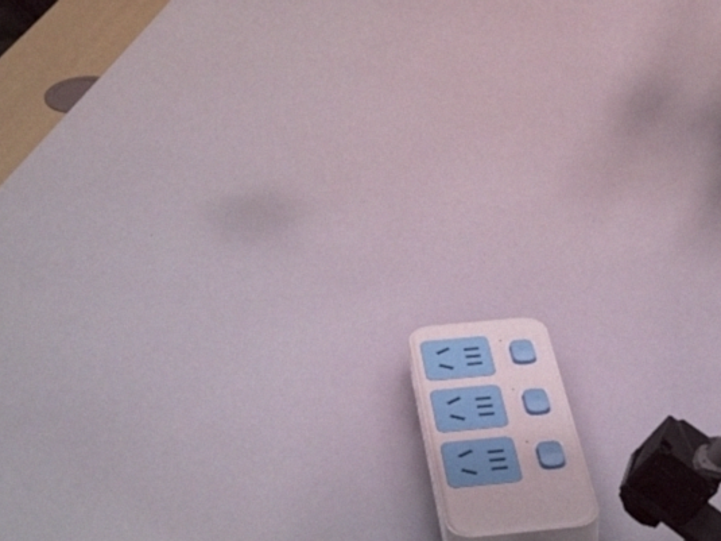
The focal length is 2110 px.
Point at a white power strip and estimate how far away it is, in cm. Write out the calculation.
Pixel: (489, 405)
Opposite edges: (427, 464), (577, 435)
Span in pixels = √((577 − 427)² + (464 − 435)²) = 153 px
Actual span ≈ 7.2 cm
Distance from the camera = focal length × actual span ÷ span in pixels = 2110 × 7.2 ÷ 153 = 99.3 cm
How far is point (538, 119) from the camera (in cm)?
130.5
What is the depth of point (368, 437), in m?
1.040
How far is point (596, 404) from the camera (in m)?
1.060
